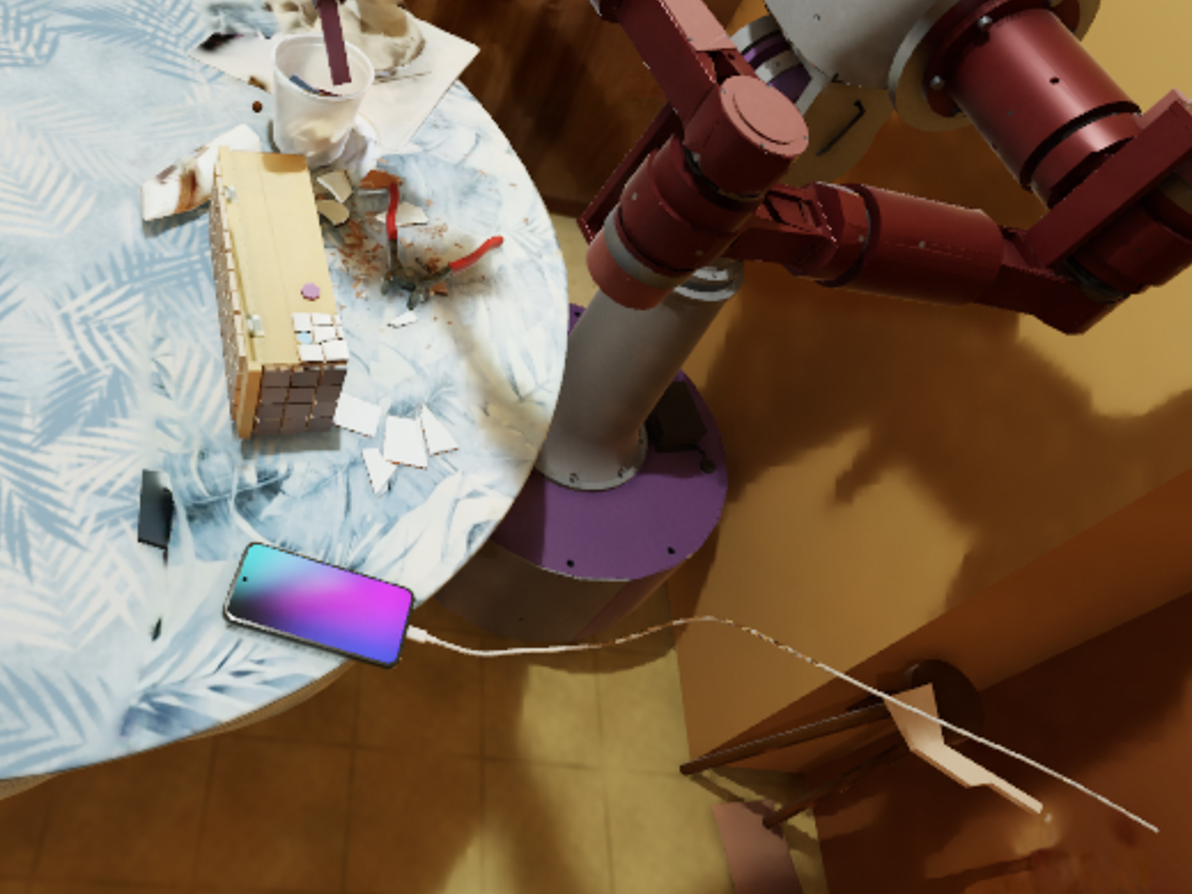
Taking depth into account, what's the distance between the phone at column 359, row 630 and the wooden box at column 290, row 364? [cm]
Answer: ~23.6 centimetres
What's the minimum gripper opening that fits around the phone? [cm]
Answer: Looks like 7.8 centimetres.
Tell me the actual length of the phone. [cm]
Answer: 15.4 centimetres or so.
